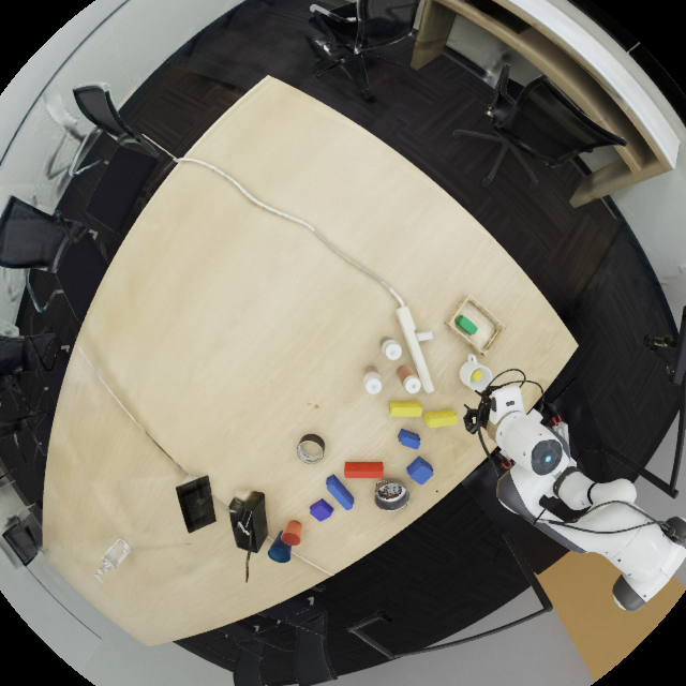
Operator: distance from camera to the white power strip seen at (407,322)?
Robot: 80.2 centimeters.
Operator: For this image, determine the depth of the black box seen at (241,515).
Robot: 94.0 centimeters.
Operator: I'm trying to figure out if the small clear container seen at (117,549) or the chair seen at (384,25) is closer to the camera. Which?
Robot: The chair.
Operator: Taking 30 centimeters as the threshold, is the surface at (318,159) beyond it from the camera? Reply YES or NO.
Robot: YES.
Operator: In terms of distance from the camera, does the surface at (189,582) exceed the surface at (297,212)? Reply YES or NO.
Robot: YES.
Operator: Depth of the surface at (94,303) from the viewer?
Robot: 88.9 centimeters.
